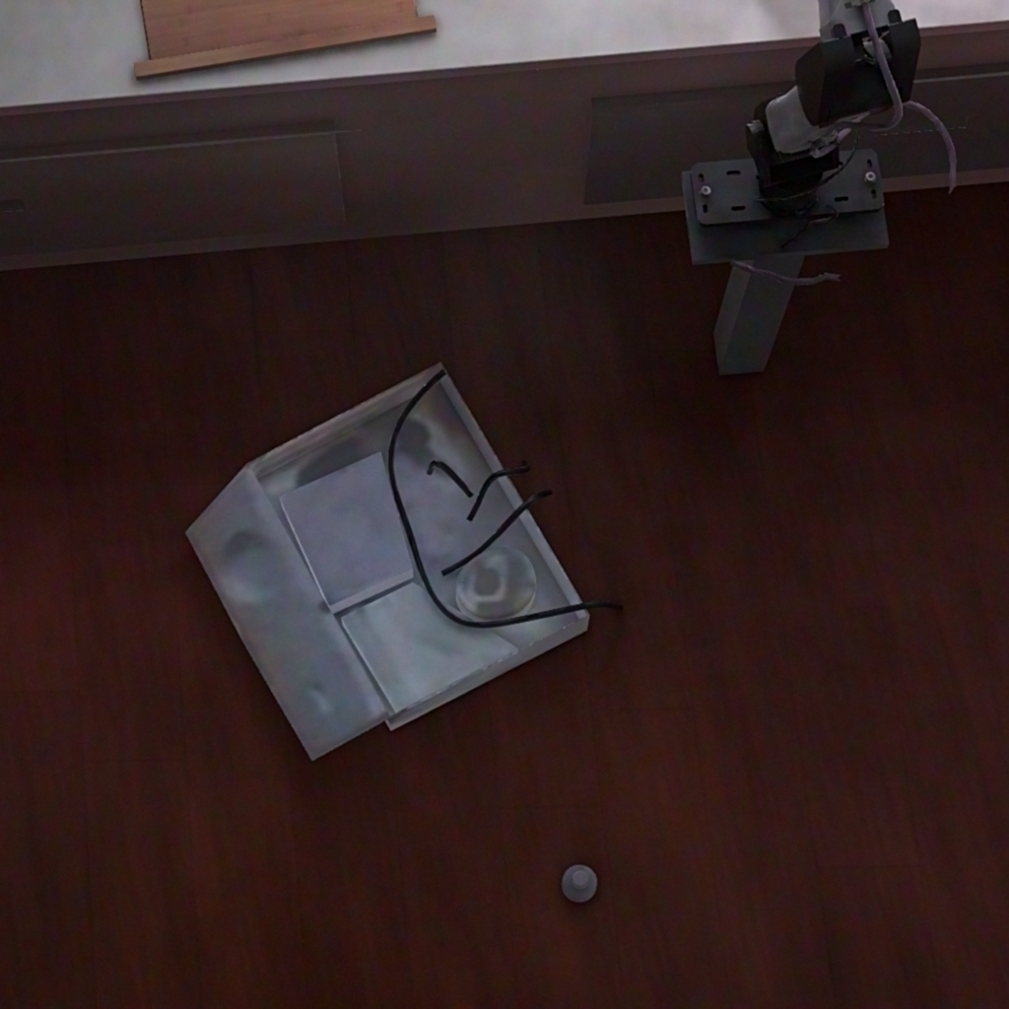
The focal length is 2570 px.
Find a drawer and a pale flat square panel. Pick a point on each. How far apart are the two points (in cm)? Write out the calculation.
Drawer: at (269, 161), depth ≈ 296.0 cm
Pale flat square panel: at (355, 512), depth ≈ 309.0 cm
Gap in the image plane ≈ 41.6 cm
Depth gap = 309.0 - 296.0 = 13.0 cm
Straight-line distance = √(gap in the image plane² + depth gap²) = √(41.6² + 13.0²) = 43.6 cm
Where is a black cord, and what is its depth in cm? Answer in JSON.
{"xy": [441, 372], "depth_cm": 311.0}
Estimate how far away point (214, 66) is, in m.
2.79
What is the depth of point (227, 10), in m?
2.81
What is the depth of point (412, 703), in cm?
302.6
